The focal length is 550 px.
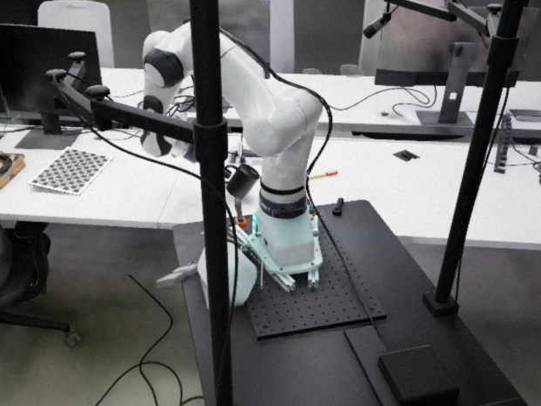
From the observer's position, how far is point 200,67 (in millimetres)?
626

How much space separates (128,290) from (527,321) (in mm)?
1833

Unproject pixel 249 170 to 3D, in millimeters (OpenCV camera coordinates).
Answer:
(-73, -112, 1876)

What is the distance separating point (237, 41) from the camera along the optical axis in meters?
1.27

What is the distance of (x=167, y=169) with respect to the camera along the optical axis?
2.08 meters

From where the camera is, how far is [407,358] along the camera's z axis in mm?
1106

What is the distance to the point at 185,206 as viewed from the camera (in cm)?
186.6

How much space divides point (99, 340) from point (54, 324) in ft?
0.66

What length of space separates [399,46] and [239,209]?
47.49 inches

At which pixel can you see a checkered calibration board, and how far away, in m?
[63,172], 2.017 m

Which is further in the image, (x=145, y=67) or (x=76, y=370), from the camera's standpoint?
(x=76, y=370)

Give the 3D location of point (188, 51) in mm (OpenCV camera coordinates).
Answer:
(-188, -348, 1250)

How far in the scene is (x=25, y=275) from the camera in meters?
2.04

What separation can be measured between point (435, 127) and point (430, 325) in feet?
4.54

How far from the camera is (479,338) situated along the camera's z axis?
93.45 inches

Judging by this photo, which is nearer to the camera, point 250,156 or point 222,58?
point 222,58

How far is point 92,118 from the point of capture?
0.79 m

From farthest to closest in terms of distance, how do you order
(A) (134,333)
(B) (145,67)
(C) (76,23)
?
(C) (76,23) → (A) (134,333) → (B) (145,67)
